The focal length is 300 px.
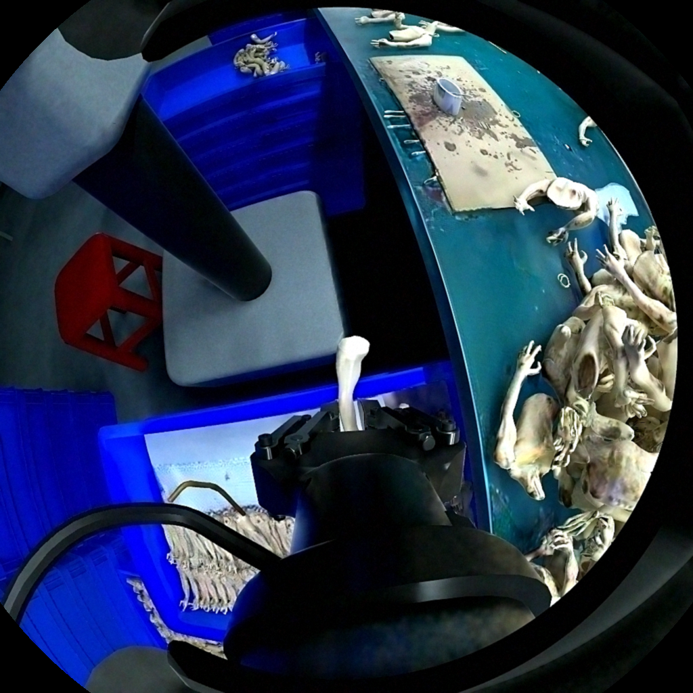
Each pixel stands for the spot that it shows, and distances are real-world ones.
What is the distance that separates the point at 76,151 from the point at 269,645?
12.76 inches

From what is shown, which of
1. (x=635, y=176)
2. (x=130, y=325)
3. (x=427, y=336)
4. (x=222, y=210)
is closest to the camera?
(x=635, y=176)

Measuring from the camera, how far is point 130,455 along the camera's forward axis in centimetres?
38.1

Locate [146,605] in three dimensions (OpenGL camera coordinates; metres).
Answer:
(-0.777, -1.006, -0.645)

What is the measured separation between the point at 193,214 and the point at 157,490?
0.469 metres

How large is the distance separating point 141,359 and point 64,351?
670 millimetres

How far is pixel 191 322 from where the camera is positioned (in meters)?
0.714

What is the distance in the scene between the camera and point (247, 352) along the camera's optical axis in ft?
2.270

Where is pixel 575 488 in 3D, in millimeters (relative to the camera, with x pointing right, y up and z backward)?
(207, -128, -190)

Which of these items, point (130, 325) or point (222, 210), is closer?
point (222, 210)

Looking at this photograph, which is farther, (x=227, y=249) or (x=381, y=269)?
(x=381, y=269)

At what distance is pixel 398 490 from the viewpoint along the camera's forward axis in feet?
0.228

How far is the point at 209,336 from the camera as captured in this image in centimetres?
70.5

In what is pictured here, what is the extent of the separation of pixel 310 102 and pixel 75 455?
1.317m

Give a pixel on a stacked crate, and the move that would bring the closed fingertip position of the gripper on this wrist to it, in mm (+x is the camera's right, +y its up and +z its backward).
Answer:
[283, 114], offset (-151, 591, -309)

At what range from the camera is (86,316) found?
59.2 centimetres

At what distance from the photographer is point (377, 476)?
76 mm

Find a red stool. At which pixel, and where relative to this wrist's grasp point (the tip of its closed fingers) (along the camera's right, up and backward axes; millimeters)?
(101, 291), offset (-652, 190, -360)

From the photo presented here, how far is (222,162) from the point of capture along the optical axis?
636 millimetres
